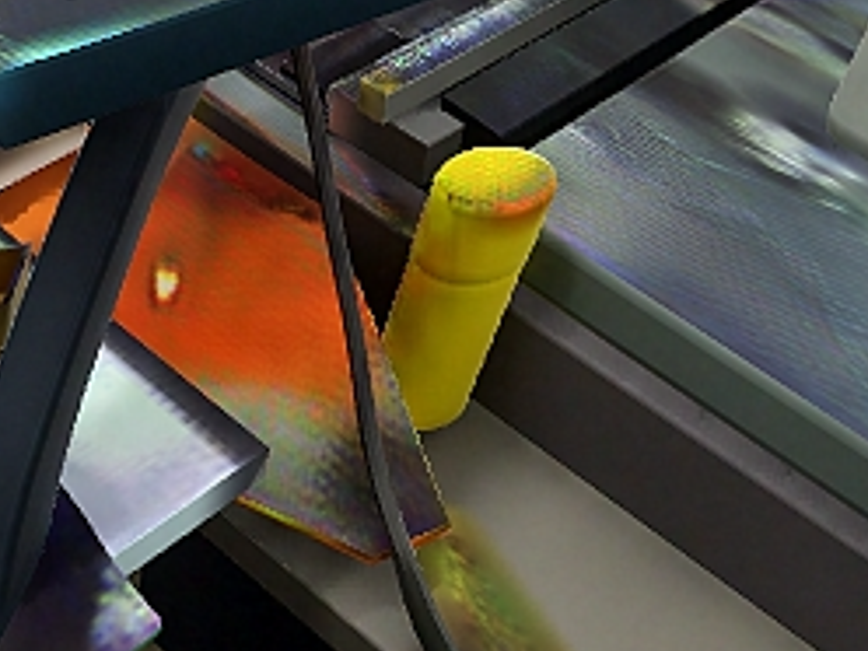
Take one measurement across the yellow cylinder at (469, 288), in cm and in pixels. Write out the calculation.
Physical span: about 6.7 cm
Endpoints: (406, 263), (507, 303)
Span in pixels = sqrt((507 - 406)^2 + (303 - 263)^2) = 109 px
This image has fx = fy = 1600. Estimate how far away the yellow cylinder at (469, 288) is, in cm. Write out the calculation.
Depth = focal length * physical span / span in pixels = 1600 * 6.7 / 109 = 98.3 cm
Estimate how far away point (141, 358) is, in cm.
88.2
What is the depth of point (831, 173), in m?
1.043
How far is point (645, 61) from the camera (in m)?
1.145
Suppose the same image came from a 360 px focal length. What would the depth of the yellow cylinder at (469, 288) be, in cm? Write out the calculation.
Depth = focal length * physical span / span in pixels = 360 * 6.7 / 109 = 22.1 cm
